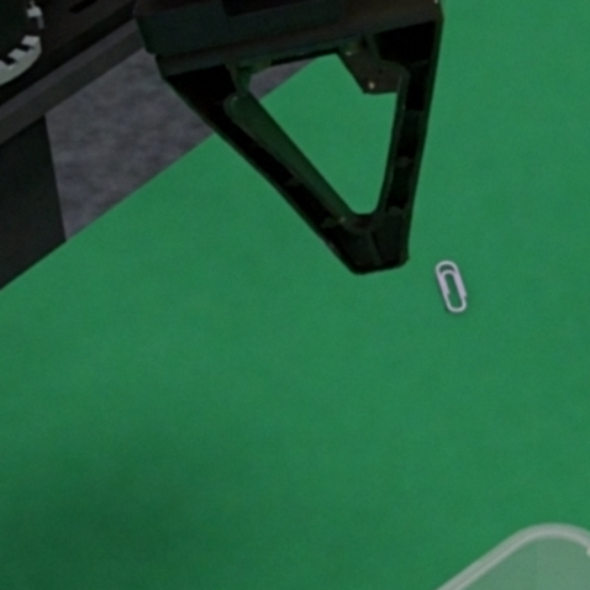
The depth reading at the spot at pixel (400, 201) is 43 cm.
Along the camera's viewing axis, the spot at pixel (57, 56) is 82 cm out.
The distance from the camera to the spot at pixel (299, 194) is 43 cm.
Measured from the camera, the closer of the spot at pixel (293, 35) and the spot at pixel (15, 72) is the spot at pixel (293, 35).
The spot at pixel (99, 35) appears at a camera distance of 83 cm.
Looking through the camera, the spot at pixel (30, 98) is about 81 cm away.
